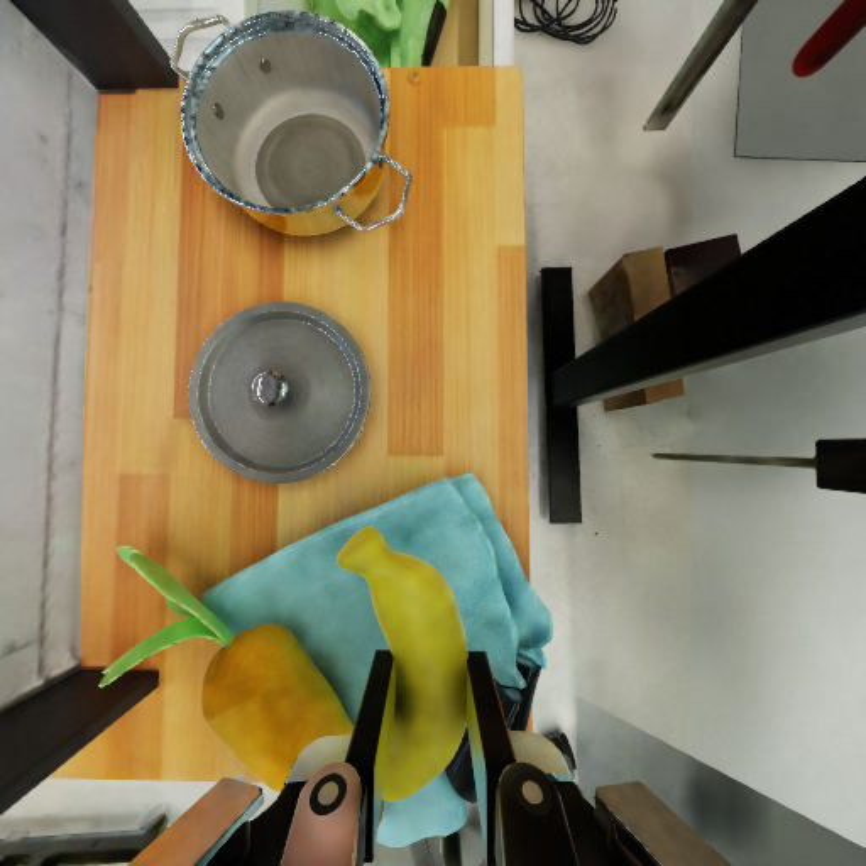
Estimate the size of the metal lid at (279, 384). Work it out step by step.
True size ≈ 9.9 cm
Opposite edges: (279, 301), (279, 483)
Apparent size = 483 - 301 = 182 px
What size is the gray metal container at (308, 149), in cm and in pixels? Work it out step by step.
True size ≈ 9.9 cm
Opposite edges: (184, 140), (390, 108)
Apparent size = √((390 - 184)² + (140 - 108)²) = 208 px
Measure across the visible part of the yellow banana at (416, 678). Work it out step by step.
True size ≈ 7.4 cm
Opposite edges: (391, 548), (435, 777)
Apparent size = √((435 - 391)² + (777 - 548)²) = 233 px
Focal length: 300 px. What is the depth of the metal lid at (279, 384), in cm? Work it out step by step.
Depth = focal length · true size / apparent size = 300 · 9.9 / 182 = 16.3 cm
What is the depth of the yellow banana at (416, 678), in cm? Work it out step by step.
Depth = focal length · true size / apparent size = 300 · 7.4 / 233 = 9.5 cm
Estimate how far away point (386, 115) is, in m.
0.138
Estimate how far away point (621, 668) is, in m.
0.709
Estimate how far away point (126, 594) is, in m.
0.162
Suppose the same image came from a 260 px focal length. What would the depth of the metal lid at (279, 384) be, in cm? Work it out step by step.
Depth = focal length · true size / apparent size = 260 · 9.9 / 182 = 14.1 cm
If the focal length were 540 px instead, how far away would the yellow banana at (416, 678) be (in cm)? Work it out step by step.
Depth = focal length · true size / apparent size = 540 · 7.4 / 233 = 17.2 cm
